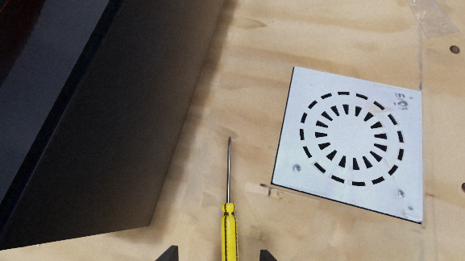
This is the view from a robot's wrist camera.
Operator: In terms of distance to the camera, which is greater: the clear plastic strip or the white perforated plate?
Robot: Out of the clear plastic strip and the white perforated plate, the one further from the camera is the clear plastic strip.
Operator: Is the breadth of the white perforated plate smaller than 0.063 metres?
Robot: no
